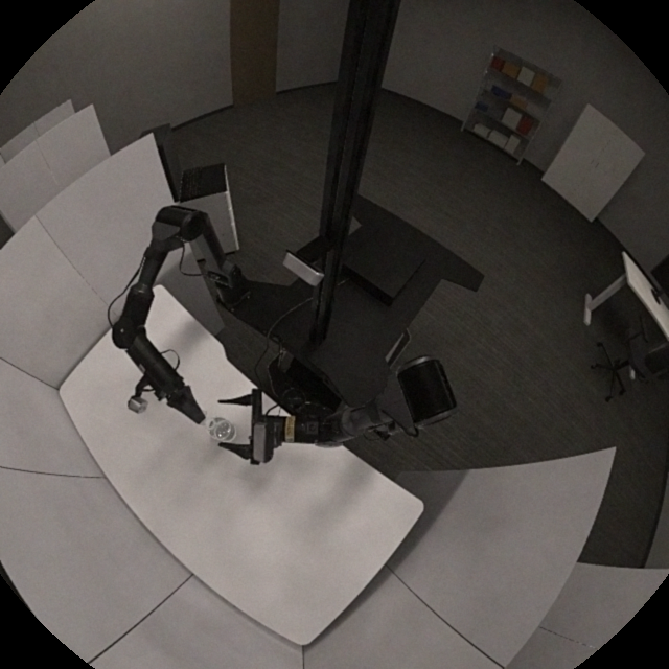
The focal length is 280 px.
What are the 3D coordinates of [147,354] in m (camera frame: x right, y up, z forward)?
(-0.356, -0.039, 0.460)

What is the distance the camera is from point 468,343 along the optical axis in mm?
1838

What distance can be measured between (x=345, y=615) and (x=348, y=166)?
1081 mm

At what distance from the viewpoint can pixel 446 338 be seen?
1.834m

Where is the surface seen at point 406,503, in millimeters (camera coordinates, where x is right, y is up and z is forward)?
(208, -490, 705)

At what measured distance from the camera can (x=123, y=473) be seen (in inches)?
24.69

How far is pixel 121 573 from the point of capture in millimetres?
332

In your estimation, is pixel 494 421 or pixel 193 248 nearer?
pixel 494 421

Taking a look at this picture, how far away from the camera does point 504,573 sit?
31.4cm

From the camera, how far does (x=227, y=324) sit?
5.549 ft

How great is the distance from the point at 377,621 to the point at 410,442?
43.83 inches

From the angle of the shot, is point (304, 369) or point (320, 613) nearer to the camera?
point (320, 613)

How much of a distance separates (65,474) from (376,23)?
41.51 inches

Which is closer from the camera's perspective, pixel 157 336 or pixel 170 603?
pixel 170 603

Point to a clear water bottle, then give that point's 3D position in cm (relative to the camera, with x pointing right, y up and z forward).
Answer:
(214, 425), at (-27.7, -21.2, 59.4)

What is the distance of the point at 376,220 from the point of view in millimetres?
1154

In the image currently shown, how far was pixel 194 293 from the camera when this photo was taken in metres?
1.200

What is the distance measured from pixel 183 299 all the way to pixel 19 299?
0.748 m
